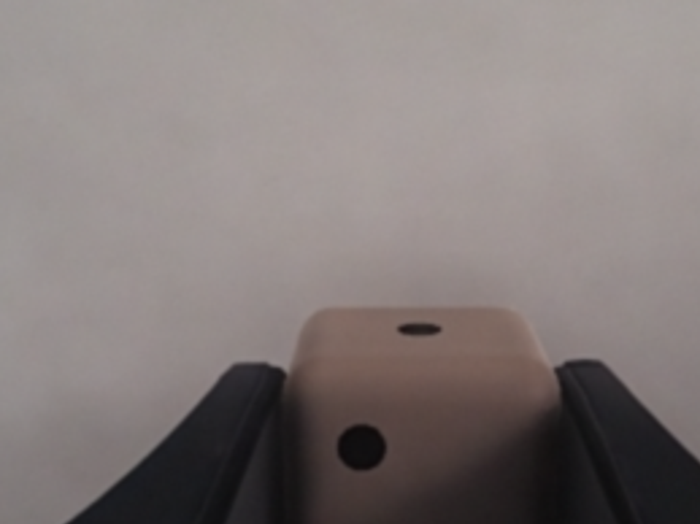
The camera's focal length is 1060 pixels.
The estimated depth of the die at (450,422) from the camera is 0.110 m.
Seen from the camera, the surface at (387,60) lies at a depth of 0.177 m.
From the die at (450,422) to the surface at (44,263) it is 0.099 m.
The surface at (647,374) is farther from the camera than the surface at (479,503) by 0.076 m.
